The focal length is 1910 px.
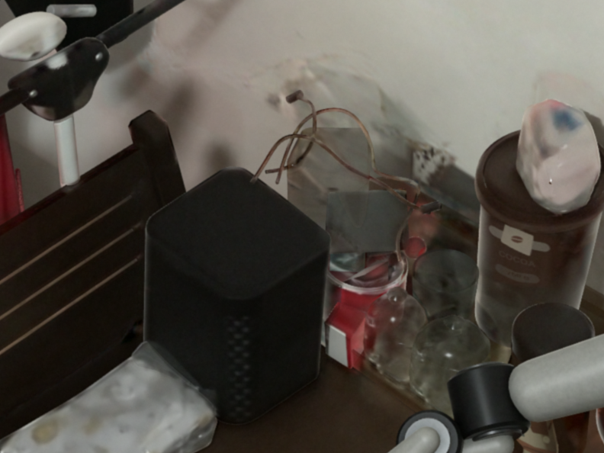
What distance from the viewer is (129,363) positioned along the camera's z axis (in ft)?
7.065

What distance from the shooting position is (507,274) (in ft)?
6.957

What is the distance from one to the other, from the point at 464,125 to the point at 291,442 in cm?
47.2

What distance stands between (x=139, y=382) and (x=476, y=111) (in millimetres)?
526

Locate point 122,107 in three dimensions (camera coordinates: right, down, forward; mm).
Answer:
(-267, -177, 2841)

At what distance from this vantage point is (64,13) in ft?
7.001

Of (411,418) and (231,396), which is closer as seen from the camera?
(411,418)

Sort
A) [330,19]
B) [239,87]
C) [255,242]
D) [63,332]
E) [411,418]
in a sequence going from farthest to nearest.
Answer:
[239,87], [330,19], [63,332], [255,242], [411,418]

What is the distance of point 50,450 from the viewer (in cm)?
205.3

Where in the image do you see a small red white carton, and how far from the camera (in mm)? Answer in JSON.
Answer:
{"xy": [338, 348], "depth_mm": 2174}

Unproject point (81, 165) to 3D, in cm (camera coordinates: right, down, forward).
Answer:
(-34.7, -9.6, 300.9)

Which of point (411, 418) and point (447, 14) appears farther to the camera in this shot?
point (447, 14)

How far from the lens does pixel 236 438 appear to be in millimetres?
2106

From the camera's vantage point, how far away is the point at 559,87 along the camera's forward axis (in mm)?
2176

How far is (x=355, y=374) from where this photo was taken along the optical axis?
2180mm

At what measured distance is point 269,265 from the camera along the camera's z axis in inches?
79.55

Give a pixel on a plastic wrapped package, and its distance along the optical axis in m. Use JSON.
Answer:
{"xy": [68, 448], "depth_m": 2.054}

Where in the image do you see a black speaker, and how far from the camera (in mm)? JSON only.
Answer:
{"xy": [239, 345], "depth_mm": 2043}

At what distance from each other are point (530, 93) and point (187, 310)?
48.2 centimetres

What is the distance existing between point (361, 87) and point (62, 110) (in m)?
0.485
